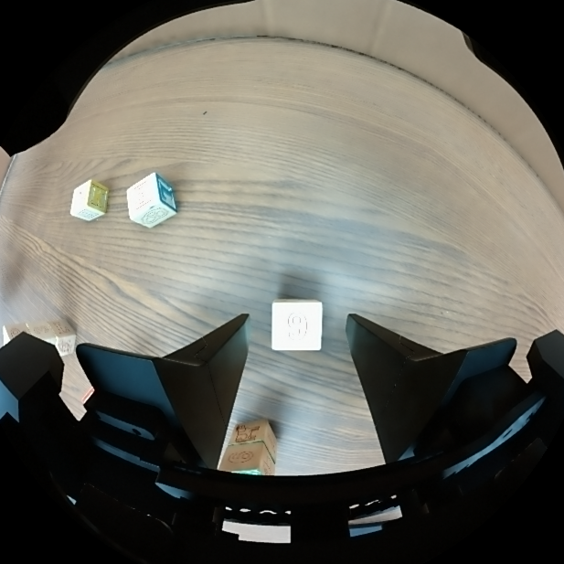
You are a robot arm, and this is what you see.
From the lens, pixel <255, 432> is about 0.14 m away.
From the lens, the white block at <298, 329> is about 0.13 m away.
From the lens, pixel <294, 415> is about 0.16 m away.
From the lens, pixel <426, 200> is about 0.16 m away.
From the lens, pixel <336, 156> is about 0.16 m away.
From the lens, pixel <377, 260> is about 0.16 m away.
